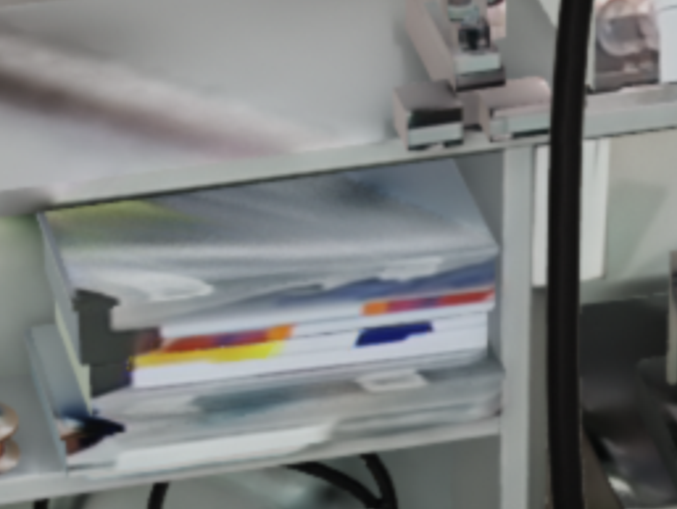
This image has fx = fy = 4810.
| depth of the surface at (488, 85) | 2.42 m |
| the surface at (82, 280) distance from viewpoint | 2.44 m |
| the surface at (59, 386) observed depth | 2.49 m |
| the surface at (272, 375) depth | 2.47 m |
